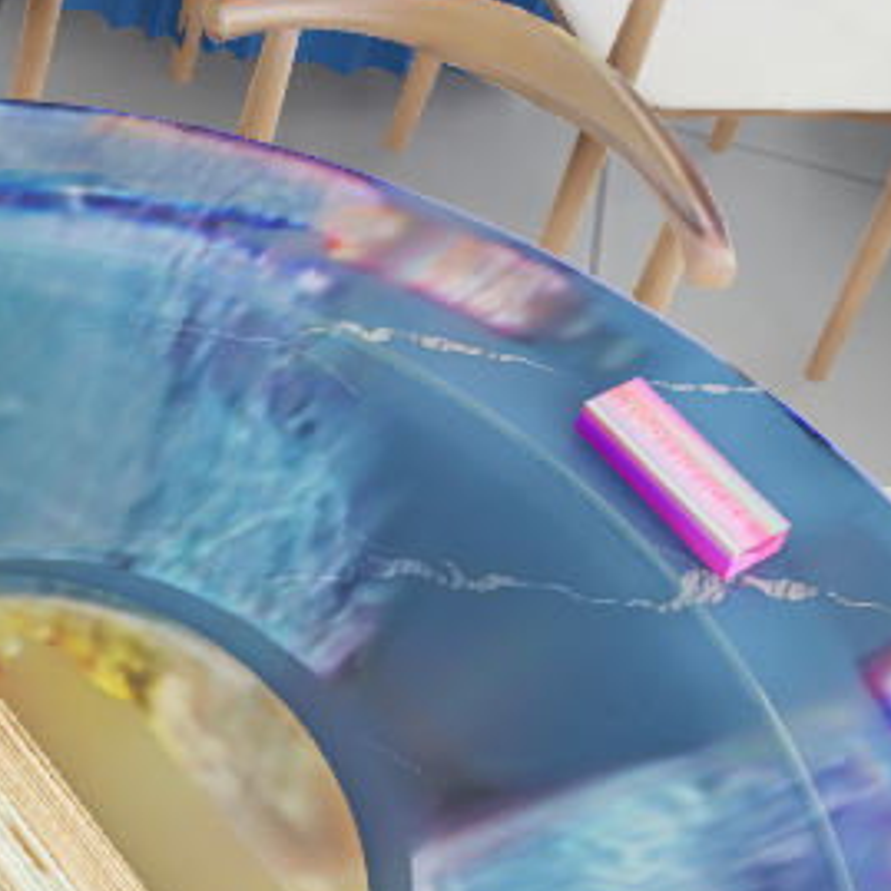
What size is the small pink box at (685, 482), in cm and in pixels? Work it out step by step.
Physical size ≈ 15.7 cm
Endpoints: (599, 396), (763, 559)
Size in pixels = √((763 - 599)² + (559 - 396)²) = 231 px
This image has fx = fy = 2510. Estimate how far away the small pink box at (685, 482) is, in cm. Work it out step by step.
Depth = focal length · physical size / size in pixels = 2510 · 15.7 / 231 = 170.6 cm
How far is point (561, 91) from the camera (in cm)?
217.1
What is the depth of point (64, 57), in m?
3.171
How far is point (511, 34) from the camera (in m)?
2.179
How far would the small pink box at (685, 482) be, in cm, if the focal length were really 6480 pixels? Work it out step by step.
Depth = focal length · physical size / size in pixels = 6480 · 15.7 / 231 = 440.4 cm
